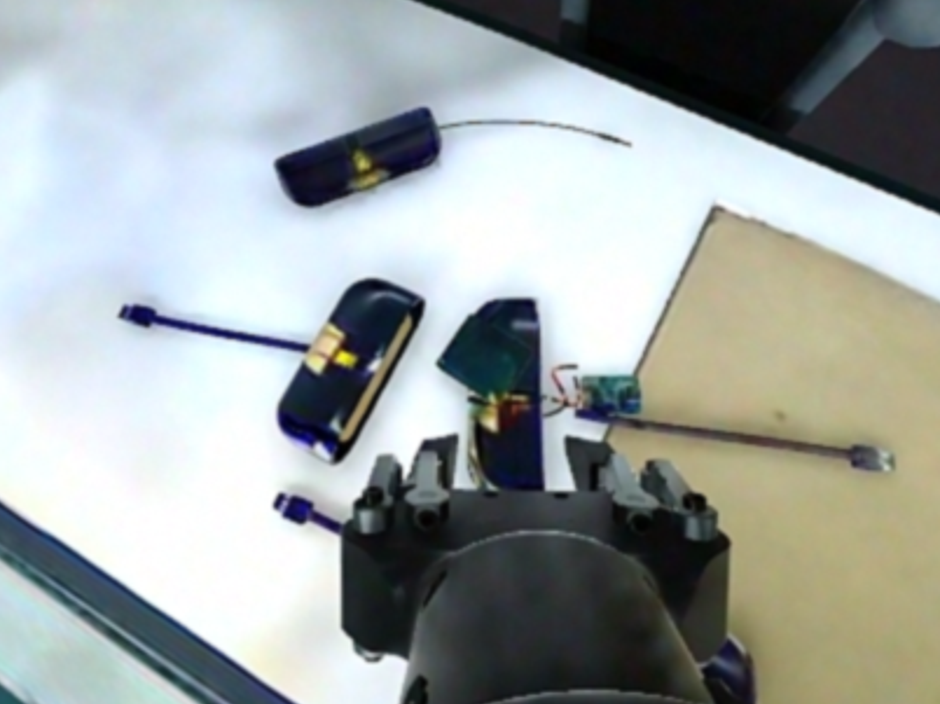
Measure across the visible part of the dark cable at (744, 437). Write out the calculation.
Actual size ≈ 15.6 cm
Edges: (575, 409), (895, 462)
Size in pixels = √((895 - 575)² + (462 - 409)²) = 324 px
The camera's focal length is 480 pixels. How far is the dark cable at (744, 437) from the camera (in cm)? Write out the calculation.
Distance = focal length · actual size / size in pixels = 480 · 15.6 / 324 = 23.1 cm
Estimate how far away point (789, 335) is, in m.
0.255
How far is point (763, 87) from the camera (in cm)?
33.6
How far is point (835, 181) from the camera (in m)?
0.285
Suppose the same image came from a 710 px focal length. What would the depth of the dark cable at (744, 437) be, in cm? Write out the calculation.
Distance = focal length · actual size / size in pixels = 710 · 15.6 / 324 = 34.2 cm
